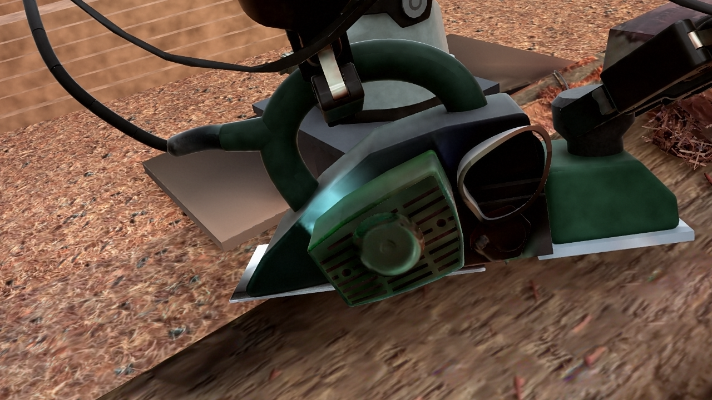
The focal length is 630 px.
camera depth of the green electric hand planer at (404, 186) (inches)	15
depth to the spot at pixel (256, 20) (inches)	14
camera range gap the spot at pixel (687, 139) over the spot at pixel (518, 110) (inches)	6
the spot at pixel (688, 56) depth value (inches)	13
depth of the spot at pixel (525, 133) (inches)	16
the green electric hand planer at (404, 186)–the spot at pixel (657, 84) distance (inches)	6
